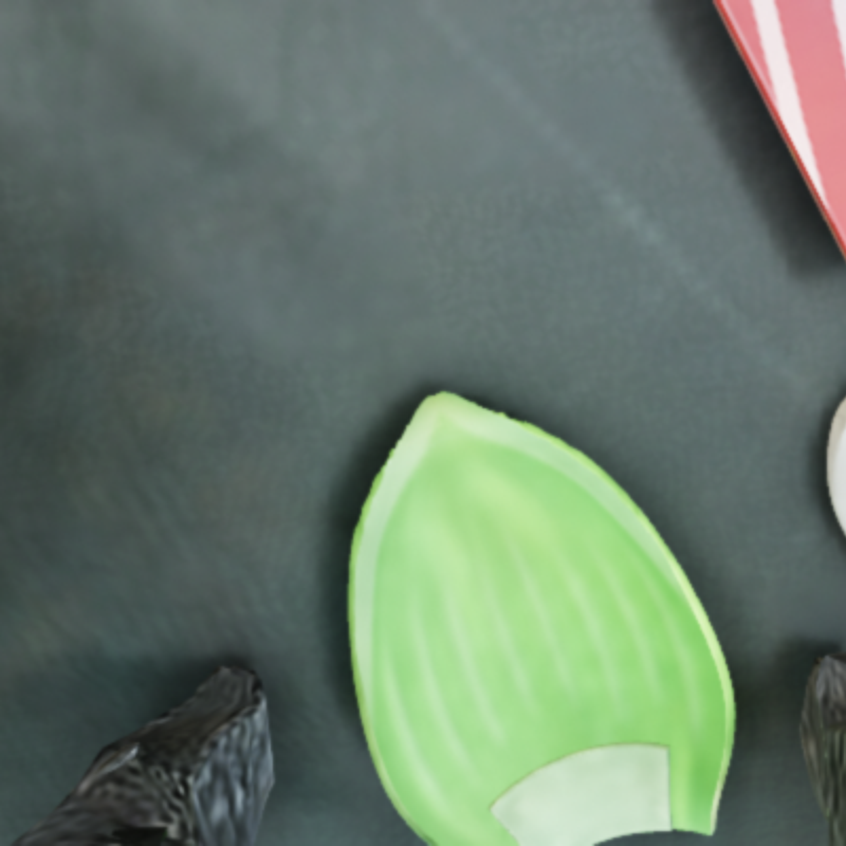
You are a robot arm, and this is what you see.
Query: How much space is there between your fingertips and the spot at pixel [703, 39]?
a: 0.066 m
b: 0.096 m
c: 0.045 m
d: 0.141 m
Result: a
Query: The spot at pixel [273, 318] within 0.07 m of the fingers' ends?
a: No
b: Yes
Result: b
